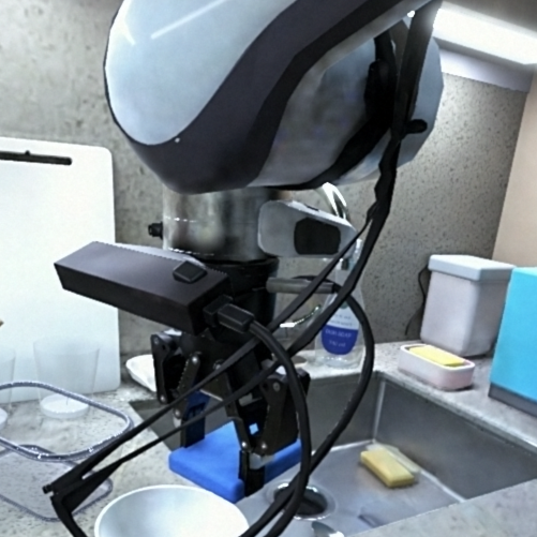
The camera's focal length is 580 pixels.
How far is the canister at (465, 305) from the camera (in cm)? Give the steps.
True span ≈ 16.0 cm
Edge pixels: (427, 298), (501, 313)
Span in the image = sqrt((501 - 427)^2 + (313 - 298)^2) = 76 px
Depth = focal length * true span / span in the image = 580 * 16.0 / 76 = 122.1 cm
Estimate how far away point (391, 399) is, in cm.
112.0
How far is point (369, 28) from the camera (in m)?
0.196
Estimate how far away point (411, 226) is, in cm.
127.0
